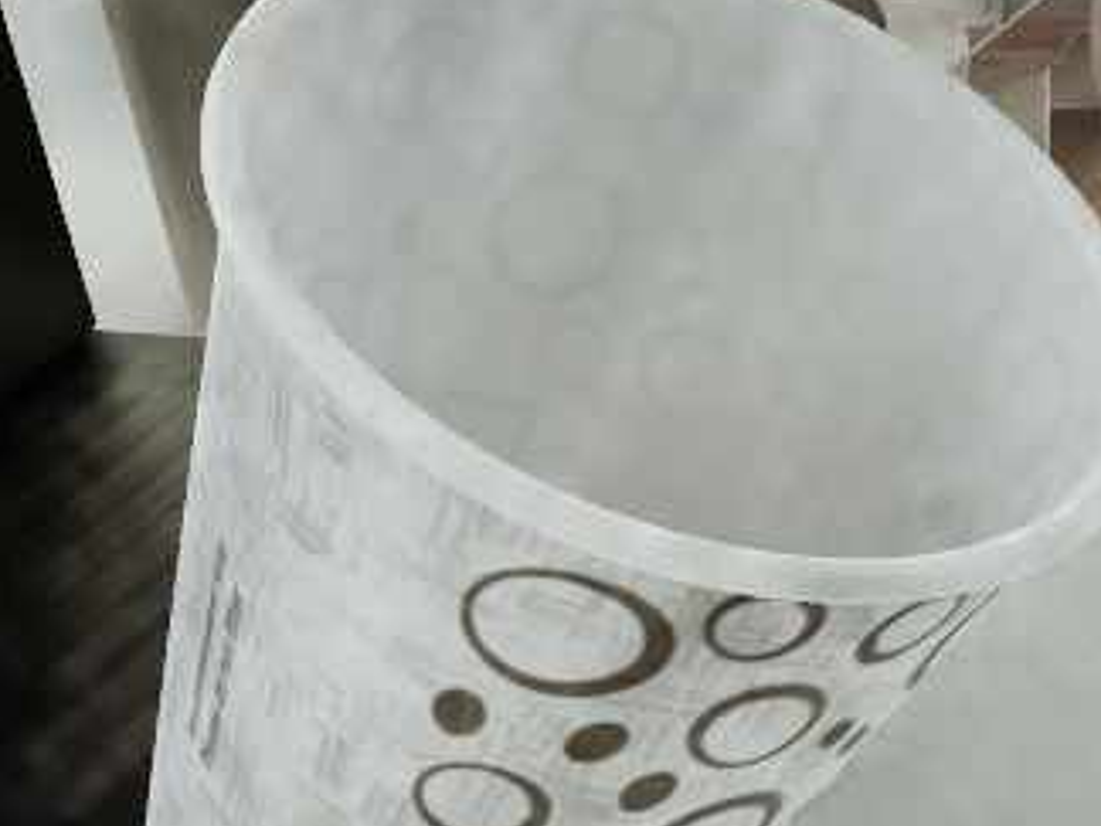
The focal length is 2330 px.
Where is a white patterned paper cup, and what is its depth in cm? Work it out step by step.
Location: (616, 273)
Edge pixels: (146, 815), (896, 41)
Size in the image = sqrt((896 - 146)^2 + (815 - 41)^2) = 1078 px
Real size: about 11.2 cm
Distance = focal length * real size / size in the image = 2330 * 11.2 / 1078 = 24.2 cm
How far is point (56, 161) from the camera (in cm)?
64.7
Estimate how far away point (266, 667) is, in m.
0.214
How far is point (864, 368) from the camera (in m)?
0.247
